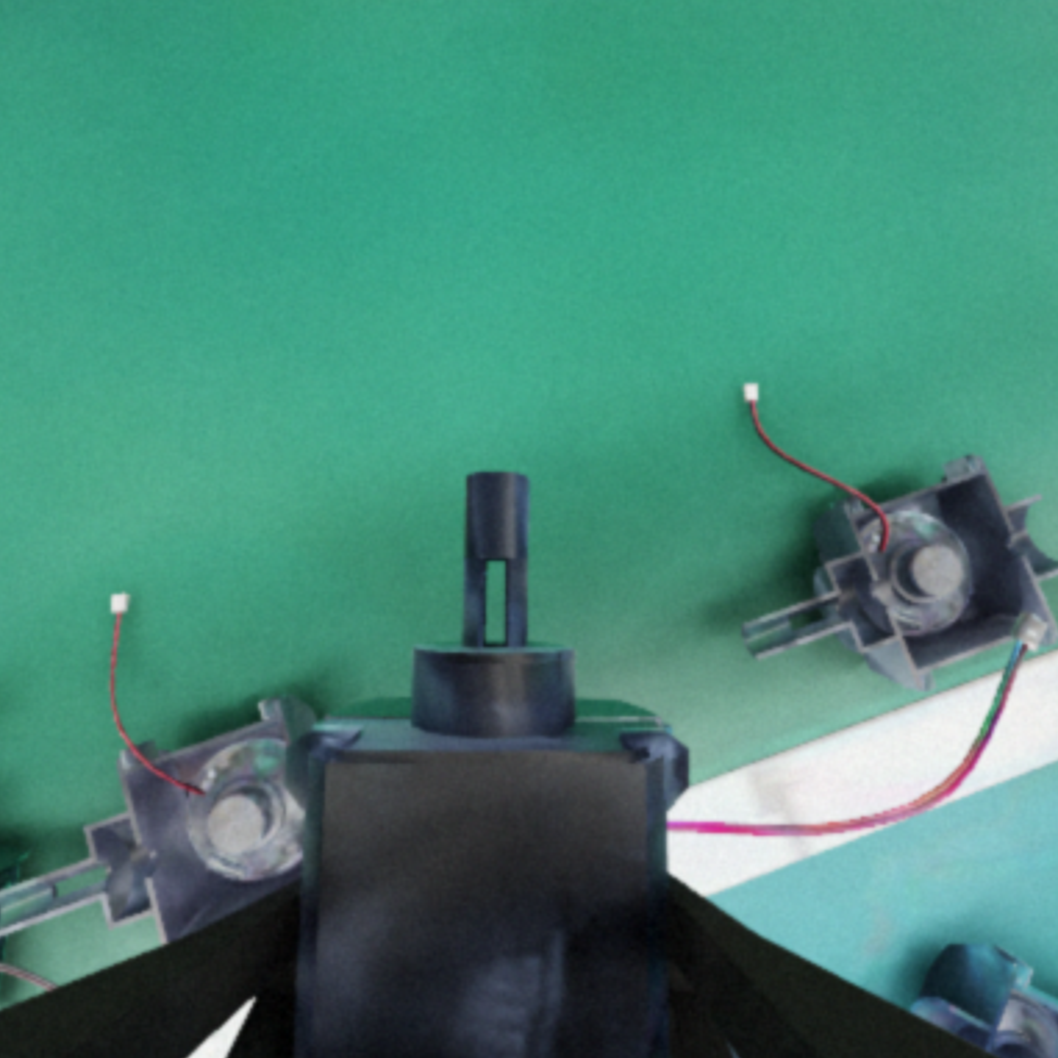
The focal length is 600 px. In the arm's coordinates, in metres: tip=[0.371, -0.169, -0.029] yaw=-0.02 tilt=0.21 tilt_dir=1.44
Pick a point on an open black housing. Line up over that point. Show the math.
Open black housing: pixel (1028, 628)
Spot straight below the gripper: (493, 874)
Gap right in the picture ≈ 0.117 m
Gap up in the picture ≈ 0.050 m
Picture right, in the arm's axes = (cos(yaw), sin(yaw)) = (cos(-0.02), sin(-0.02)) = (1.000, -0.020)
Picture up, in the arm's axes = (-sin(yaw), cos(yaw)) = (0.020, 1.000)
Move = gap right · picture right + gap up · picture up = 0.117 · (1.000, -0.020) + 0.050 · (0.020, 1.000) = (0.118, 0.048) m
Target = tip + move = (0.371, -0.169) + (0.118, 0.048) = (0.489, -0.121) m
Distance to move = √(0.118² + 0.048²) = 0.127 m
Lined up before moving (within 0.02 m)? 0.127 ≥ 0.02, so no
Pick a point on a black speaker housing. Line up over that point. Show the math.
Black speaker housing: pixel (187, 823)
Spot straight below the gripper: (493, 874)
Gap right in the picture ≈ -0.114 m
Gap up in the picture ≈ -0.022 m (as if seen from straight overhead; perspective puts the point's pixel above the landing spot)
Picture right, in the arm's axes = (cos(yaw), sin(yaw)) = (cos(-0.02), sin(-0.02)) = (1.000, -0.020)
Picture up, in the arm's axes = (-sin(yaw), cos(yaw)) = (0.020, 1.000)
Move = gap right · picture right + gap up · picture up = -0.114 · (1.000, -0.020) + (-0.022) · (0.020, 1.000) = (-0.114, -0.020) m
Target = tip + move = (0.371, -0.169) + (-0.114, -0.020) = (0.257, -0.189) m
Distance to move = √((-0.114)² + (-0.020)²) = 0.116 m
Lined up before moving (within 0.02 m)? 0.116 ≥ 0.02, so no
